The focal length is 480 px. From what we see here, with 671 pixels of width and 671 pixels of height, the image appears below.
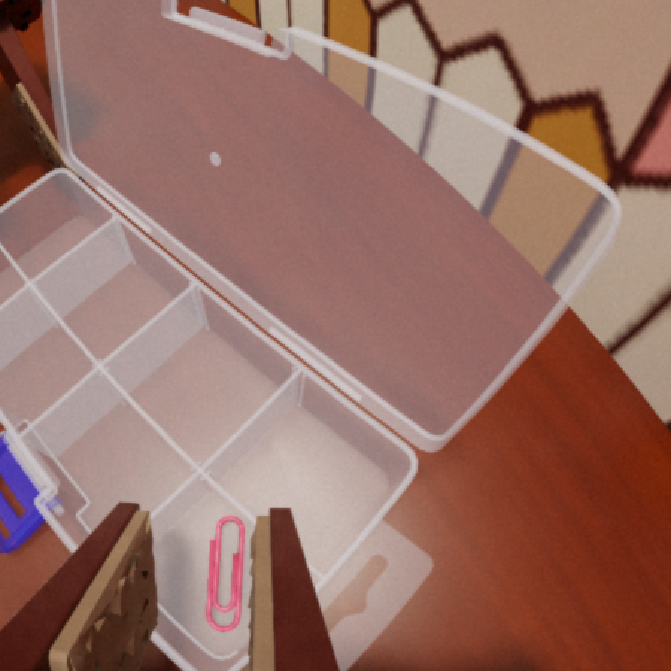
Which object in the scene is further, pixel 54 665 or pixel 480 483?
pixel 480 483

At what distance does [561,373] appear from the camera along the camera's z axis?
0.137m

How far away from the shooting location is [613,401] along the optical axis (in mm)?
134

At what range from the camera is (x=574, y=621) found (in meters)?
0.103

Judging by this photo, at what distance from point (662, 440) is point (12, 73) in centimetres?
24.1

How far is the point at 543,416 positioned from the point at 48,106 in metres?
0.179

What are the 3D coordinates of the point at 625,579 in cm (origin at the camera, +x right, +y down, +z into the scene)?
(8.3, 7.1, 10.9)

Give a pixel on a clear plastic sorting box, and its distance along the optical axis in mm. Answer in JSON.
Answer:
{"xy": [451, 258], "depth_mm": 70}

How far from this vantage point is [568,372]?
138 mm

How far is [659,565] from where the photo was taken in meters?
0.111

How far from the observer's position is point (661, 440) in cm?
12.9

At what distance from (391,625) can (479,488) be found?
0.135ft

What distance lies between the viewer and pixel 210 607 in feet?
0.311

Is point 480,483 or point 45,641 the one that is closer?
point 45,641

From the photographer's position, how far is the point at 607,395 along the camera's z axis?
0.135 meters

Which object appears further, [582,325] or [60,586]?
[582,325]

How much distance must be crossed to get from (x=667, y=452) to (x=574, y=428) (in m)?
0.038

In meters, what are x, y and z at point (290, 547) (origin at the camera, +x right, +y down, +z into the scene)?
(-0.005, 0.030, 0.062)
